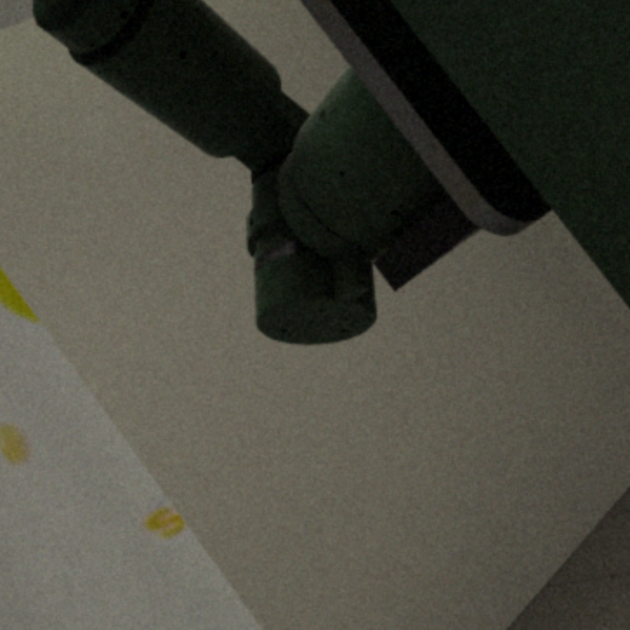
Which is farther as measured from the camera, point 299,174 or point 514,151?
point 299,174

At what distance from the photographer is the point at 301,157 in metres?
0.548

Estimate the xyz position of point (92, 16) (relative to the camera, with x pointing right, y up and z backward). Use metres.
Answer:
(-0.122, 0.164, -0.467)

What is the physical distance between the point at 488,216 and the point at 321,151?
14.5 centimetres

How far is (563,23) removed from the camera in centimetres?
34.6

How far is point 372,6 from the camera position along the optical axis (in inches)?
16.80

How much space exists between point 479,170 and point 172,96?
210 mm

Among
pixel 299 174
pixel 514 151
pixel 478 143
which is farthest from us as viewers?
pixel 299 174

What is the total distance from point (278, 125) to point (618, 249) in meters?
0.295

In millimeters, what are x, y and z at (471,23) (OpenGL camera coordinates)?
(66, 123, -373)

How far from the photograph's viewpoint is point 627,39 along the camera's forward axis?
332 mm

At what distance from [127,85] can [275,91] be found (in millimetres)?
107

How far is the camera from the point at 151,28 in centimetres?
48.7

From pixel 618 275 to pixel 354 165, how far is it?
0.587ft

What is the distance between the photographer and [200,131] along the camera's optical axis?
56.0 cm

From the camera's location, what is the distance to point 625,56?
13.20 inches

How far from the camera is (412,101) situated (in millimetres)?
413

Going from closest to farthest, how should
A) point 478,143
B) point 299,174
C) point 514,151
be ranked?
point 514,151, point 478,143, point 299,174

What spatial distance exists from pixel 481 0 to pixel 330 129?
0.532 feet

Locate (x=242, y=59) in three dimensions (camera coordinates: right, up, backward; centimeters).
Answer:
(-4.7, 16.2, -54.7)

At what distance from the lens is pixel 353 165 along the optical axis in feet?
1.665
